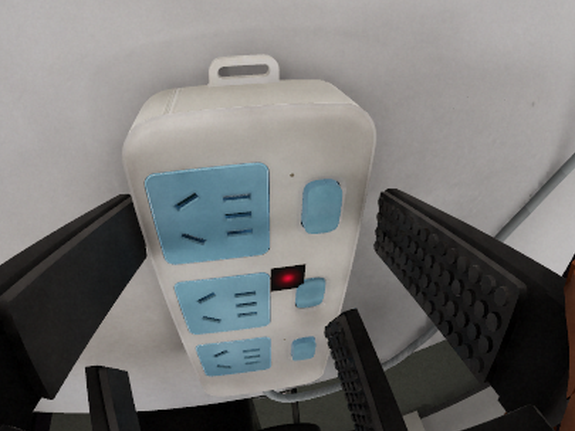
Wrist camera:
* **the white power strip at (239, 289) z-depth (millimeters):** 112
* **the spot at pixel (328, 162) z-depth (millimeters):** 89
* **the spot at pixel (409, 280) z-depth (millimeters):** 76
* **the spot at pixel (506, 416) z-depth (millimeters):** 19
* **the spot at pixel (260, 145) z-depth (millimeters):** 81
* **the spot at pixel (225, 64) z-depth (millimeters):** 87
